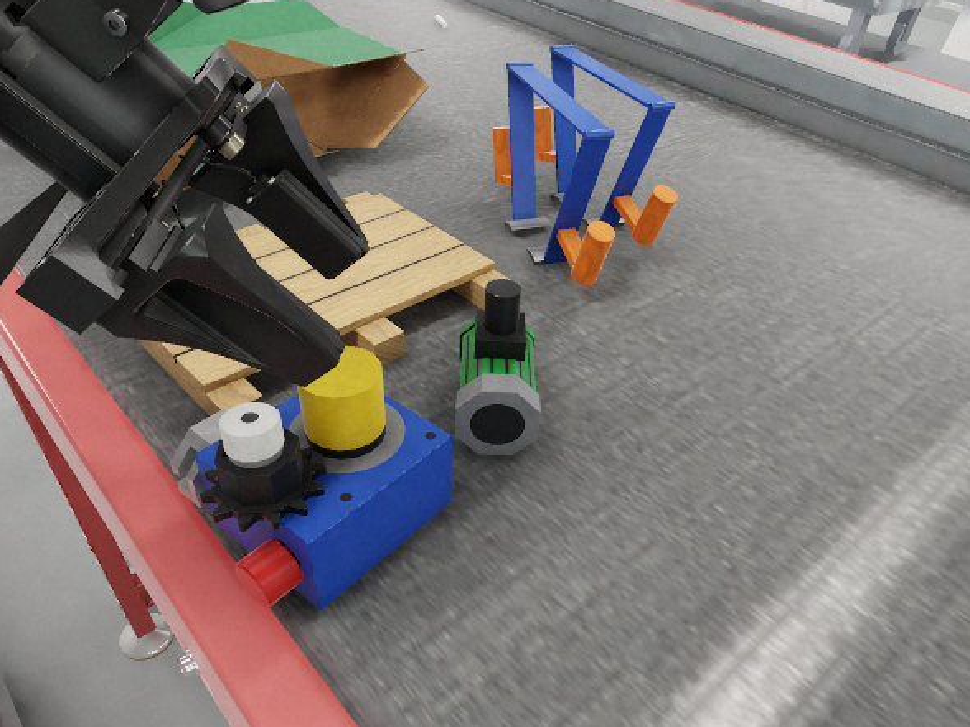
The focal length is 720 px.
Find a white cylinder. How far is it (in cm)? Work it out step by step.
Location: (244, 436)
Edge pixels: (246, 402), (258, 466)
Size in pixels = √((258 - 246)² + (466 - 402)²) = 65 px
True size ≈ 3.1 cm
Distance = focal length × true size / size in pixels = 720 × 3.1 / 65 = 34.3 cm
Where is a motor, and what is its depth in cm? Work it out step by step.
Location: (490, 342)
Edge pixels: (498, 279), (498, 454)
Size in pixels = 454 - 279 = 175 px
True size ≈ 11.0 cm
Distance = focal length × true size / size in pixels = 720 × 11.0 / 175 = 45.3 cm
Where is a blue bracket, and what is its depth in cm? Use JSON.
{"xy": [644, 140], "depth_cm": 62.4}
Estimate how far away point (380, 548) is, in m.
0.39
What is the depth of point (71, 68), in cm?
21.4
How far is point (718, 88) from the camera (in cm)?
103.5
